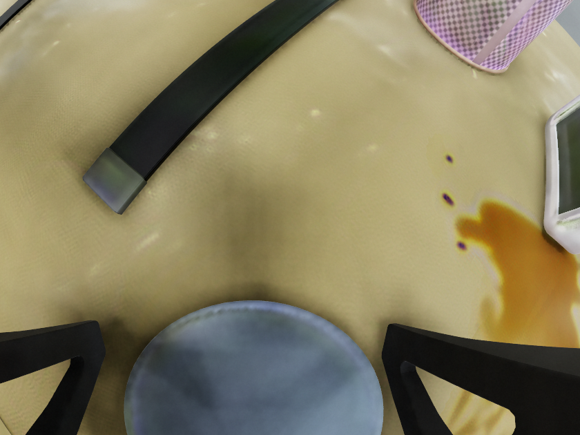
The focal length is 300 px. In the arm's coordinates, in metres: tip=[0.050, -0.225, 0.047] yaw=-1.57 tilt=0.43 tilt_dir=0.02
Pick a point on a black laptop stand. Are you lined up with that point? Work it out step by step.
Black laptop stand: pixel (119, 183)
Spot straight below the gripper: (240, 344)
Error right in the image ≈ -0.049 m
Error up in the image ≈ 0.059 m
Image right, in the arm's axes = (cos(yaw), sin(yaw)) = (cos(-1.57), sin(-1.57)) = (0.001, -1.000)
Image up, in the arm's axes = (-sin(yaw), cos(yaw)) = (1.000, 0.001)
Move = error right * image right + error up * image up = -0.049 * (0.001, -1.000) + 0.059 * (1.000, 0.001) = (0.059, 0.049) m
Goal = tip + move = (0.050, -0.225) + (0.059, 0.049) = (0.109, -0.176) m
Length of the move = sqrt(0.059^2 + 0.049^2) = 0.077 m
Lined up (within 0.02 m)? 0.077 >= 0.02, so no
